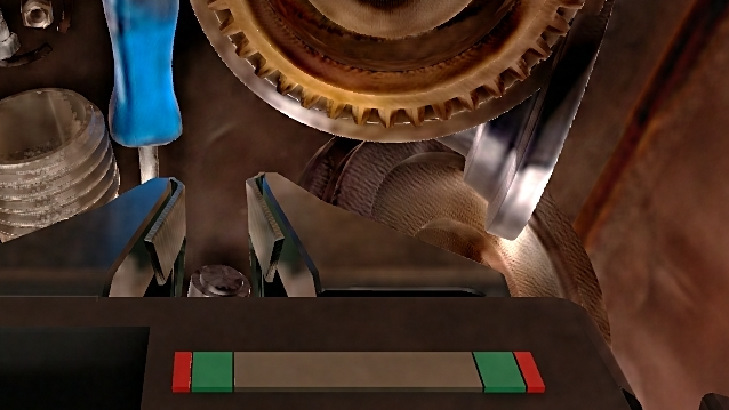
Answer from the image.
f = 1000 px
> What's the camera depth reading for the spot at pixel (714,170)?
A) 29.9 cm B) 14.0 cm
A) 29.9 cm
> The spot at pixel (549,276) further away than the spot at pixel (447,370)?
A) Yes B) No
A) Yes
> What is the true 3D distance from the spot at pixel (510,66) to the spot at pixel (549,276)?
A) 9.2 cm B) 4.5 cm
A) 9.2 cm
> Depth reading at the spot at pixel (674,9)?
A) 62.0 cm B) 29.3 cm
B) 29.3 cm
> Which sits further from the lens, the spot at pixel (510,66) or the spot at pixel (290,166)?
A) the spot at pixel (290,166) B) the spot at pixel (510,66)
A) the spot at pixel (290,166)
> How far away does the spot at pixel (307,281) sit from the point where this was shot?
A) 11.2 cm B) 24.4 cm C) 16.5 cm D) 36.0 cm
A) 11.2 cm
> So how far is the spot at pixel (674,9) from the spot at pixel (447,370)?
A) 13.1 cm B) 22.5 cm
B) 22.5 cm
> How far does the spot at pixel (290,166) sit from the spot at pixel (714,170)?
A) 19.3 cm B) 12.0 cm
B) 12.0 cm
